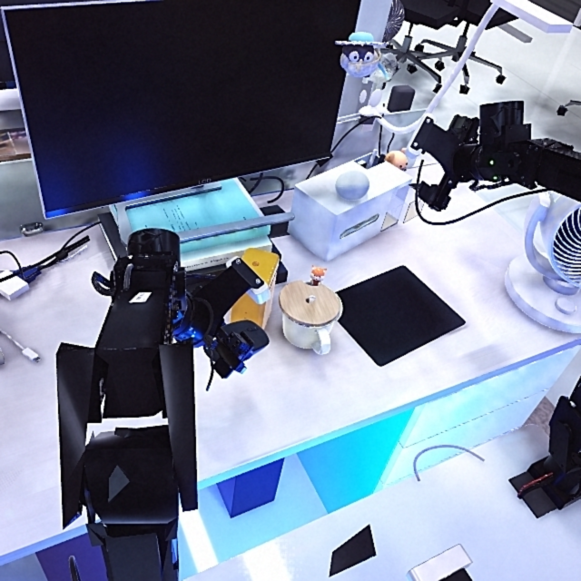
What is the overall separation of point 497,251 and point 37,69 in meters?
0.944

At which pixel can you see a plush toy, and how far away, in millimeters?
(359, 51), 885 millimeters

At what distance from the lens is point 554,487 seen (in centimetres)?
82.4

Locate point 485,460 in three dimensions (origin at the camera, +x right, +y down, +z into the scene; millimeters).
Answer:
(293, 256, 868)

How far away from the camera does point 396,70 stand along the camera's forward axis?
4.397 feet

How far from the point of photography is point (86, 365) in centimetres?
36.6

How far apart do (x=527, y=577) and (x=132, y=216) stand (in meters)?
0.822

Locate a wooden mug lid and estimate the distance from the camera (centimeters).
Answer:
(322,313), 93.0 centimeters

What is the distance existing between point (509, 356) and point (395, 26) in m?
1.020

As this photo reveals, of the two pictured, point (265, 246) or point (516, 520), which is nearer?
point (516, 520)

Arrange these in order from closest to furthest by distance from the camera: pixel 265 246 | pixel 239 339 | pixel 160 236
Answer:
pixel 160 236 < pixel 239 339 < pixel 265 246

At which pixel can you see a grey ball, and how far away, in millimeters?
(358, 184), 1072 millimeters

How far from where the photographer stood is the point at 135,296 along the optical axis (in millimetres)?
482

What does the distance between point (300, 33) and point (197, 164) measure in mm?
259

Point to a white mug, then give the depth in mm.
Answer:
(310, 336), 942 mm

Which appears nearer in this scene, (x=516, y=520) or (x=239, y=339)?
(x=239, y=339)

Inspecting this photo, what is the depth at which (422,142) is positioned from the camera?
0.919 m

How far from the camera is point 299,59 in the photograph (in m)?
0.910

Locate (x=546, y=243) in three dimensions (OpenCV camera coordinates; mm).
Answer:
(443, -81, 996)

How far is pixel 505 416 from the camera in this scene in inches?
50.37

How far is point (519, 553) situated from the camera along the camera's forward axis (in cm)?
77.3
